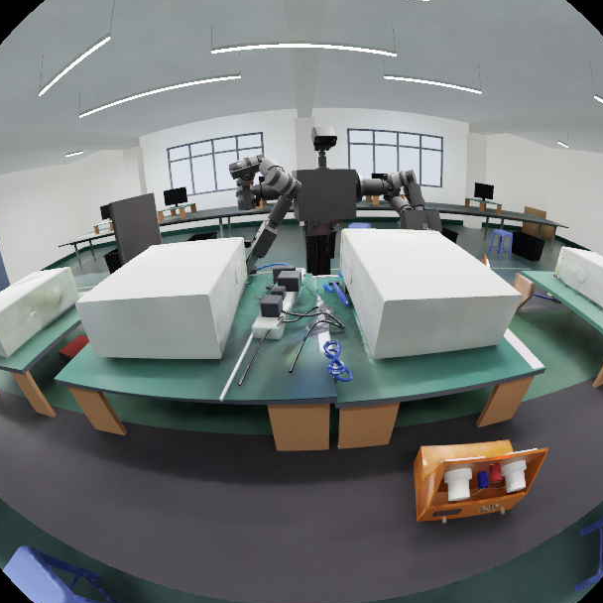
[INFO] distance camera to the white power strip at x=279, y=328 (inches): 22
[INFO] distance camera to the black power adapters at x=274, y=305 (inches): 23
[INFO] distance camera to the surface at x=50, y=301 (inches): 27
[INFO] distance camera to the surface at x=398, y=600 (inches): 21
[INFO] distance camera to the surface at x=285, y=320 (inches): 24
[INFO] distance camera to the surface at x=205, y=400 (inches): 17
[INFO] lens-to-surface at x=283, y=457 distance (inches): 20
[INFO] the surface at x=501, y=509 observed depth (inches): 12
